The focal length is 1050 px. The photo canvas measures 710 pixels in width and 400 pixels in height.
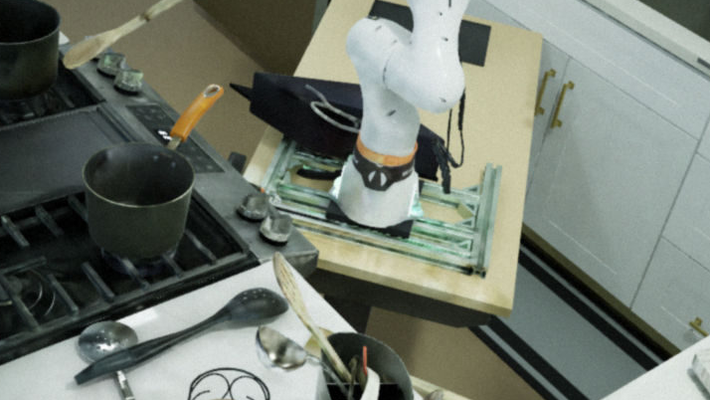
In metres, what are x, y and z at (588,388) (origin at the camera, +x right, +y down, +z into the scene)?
(0.643, 0.519, 2.900)

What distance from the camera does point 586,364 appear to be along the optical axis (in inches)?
117.11

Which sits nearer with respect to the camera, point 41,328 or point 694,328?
point 41,328

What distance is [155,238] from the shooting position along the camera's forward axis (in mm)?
1618

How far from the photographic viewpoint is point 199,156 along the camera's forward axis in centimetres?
195.3

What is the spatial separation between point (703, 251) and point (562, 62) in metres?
0.65

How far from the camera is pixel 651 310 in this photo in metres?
2.94

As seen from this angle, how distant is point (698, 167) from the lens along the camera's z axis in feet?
8.82

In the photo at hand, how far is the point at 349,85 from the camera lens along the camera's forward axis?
2314 millimetres

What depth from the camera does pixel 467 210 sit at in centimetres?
222.2

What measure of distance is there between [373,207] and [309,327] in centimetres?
75.9

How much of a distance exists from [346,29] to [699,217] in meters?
1.05

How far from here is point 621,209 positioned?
115.61 inches

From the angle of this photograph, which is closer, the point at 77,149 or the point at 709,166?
the point at 77,149

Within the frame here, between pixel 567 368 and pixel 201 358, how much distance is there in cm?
165.4

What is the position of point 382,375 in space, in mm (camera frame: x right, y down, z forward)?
(37, 238, 1427)
